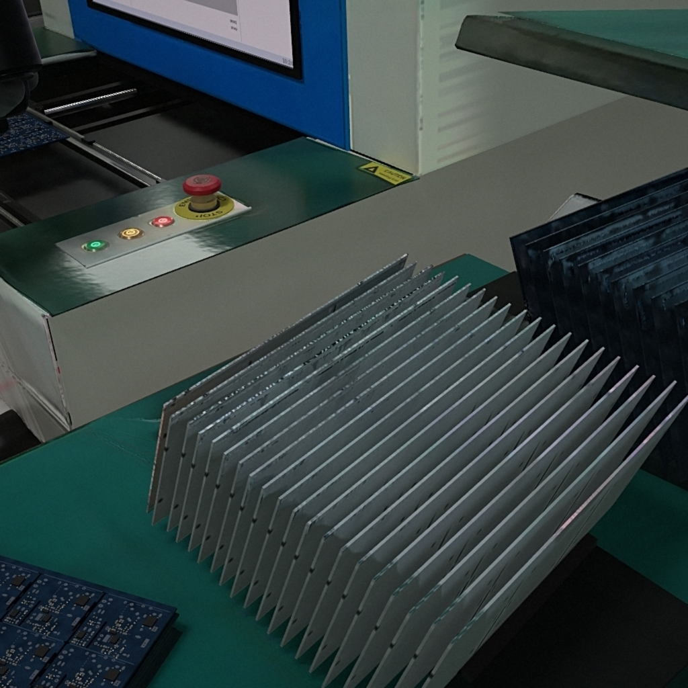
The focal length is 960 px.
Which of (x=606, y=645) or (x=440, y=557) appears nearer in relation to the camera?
(x=440, y=557)

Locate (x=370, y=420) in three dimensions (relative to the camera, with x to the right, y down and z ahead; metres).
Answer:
(0.016, 0.047, 0.597)

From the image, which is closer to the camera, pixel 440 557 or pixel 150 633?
pixel 440 557

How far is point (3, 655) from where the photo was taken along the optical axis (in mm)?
575

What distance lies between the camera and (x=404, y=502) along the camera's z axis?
1.721 feet

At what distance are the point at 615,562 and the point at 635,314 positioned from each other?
0.169 metres

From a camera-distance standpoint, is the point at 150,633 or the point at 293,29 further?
the point at 293,29

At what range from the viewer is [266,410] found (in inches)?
23.43

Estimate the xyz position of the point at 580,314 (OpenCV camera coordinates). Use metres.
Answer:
(0.171, -0.021, 0.697)

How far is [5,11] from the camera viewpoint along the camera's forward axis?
0.710 m

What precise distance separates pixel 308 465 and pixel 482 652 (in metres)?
0.147

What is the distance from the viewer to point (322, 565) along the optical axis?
0.528 metres

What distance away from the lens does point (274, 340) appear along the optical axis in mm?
659

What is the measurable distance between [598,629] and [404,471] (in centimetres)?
15.8

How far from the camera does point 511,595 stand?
1.662 ft

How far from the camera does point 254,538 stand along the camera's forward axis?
571 mm

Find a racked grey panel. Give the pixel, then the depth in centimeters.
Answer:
(533, 576), 53.2 centimeters

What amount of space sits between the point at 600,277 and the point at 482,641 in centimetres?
25.8
